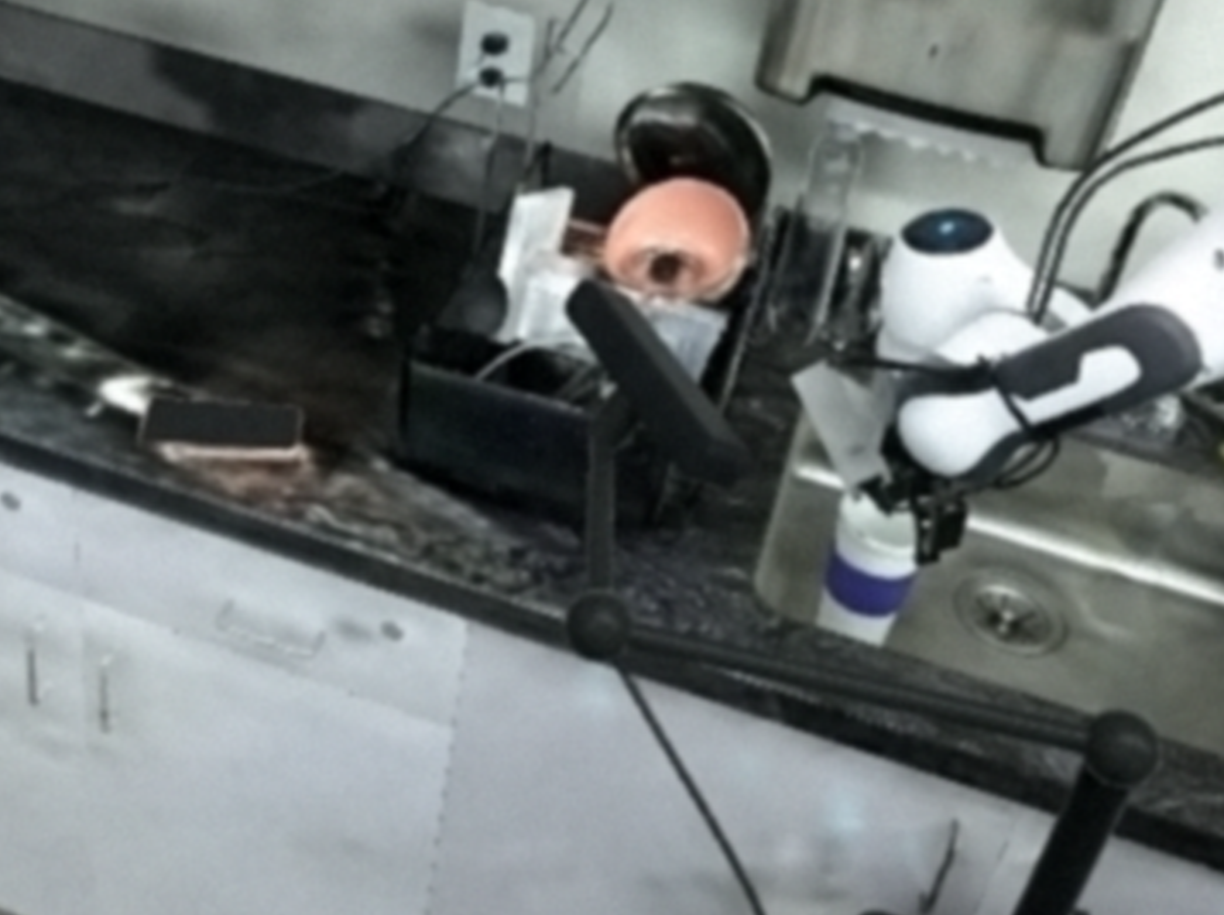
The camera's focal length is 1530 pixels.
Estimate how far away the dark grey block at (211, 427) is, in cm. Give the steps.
Actual size ≈ 15.0 cm
Opposite edges: (141, 423), (301, 434)
Apparent size = √((301 - 141)² + (434 - 423)²) = 160 px
Distance = focal length × actual size / apparent size = 1530 × 15.0 / 160 = 143.4 cm
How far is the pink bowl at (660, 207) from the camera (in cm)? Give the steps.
Actual size ≈ 13.4 cm
Opposite edges: (617, 213), (743, 252)
Apparent size = √((743 - 617)² + (252 - 213)²) = 132 px
Distance = focal length × actual size / apparent size = 1530 × 13.4 / 132 = 155.3 cm
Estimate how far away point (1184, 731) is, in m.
1.485
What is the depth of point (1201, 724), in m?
1.494
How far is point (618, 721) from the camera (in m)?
1.372
